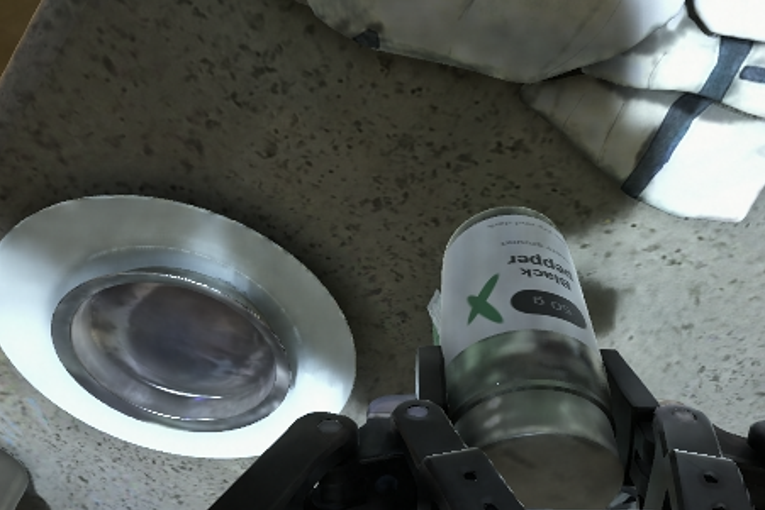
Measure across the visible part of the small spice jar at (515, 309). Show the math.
Physical span ≈ 4.2 cm
Edges: (441, 313), (586, 307)
Apparent span = √((586 − 441)² + (313 − 307)²) = 145 px
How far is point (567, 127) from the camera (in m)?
0.28
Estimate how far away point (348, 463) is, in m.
0.12
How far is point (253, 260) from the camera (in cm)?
32.5
